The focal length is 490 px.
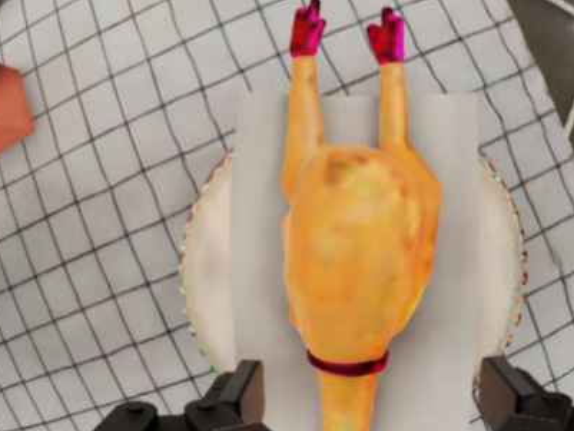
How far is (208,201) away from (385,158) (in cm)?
11.1

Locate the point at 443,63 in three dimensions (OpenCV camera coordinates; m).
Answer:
(0.134, -0.130, 0.388)

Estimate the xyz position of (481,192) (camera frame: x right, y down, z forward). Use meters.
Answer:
(0.110, -0.012, 0.259)

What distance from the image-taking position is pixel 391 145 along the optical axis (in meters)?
0.24

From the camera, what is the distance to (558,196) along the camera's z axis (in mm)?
384

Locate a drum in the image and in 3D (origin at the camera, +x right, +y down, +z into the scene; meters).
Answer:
(209, 258), at (-0.045, 0.025, 0.277)

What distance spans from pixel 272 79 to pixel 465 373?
27.9cm

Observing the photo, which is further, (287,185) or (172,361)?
(172,361)

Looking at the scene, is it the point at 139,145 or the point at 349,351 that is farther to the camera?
the point at 139,145

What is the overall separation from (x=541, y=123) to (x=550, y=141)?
0.02m

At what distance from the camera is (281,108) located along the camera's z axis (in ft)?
0.88

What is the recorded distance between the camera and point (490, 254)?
0.26 meters

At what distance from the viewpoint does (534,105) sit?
381 millimetres

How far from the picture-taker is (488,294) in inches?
10.32

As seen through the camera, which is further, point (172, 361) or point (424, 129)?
point (172, 361)

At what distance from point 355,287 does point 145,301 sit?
0.898ft

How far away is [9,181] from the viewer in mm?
436

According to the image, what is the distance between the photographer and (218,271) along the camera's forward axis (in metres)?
0.28

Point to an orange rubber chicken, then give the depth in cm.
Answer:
(371, 219), 20.1 cm
